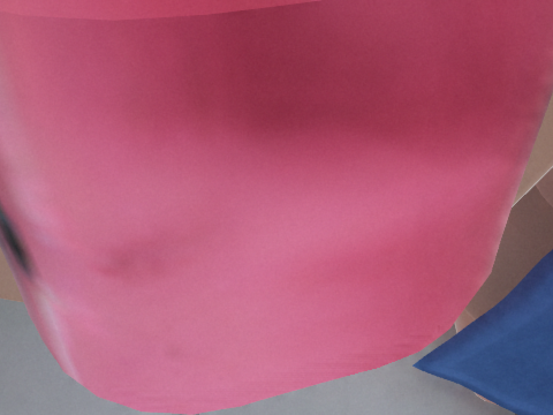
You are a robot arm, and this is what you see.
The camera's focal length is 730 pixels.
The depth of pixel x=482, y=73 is 7 centimeters.
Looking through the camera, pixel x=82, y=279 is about 8 centimeters away.
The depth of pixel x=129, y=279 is 8 centimeters.
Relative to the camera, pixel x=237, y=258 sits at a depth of 8 centimeters.
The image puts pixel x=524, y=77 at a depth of 8 centimeters.
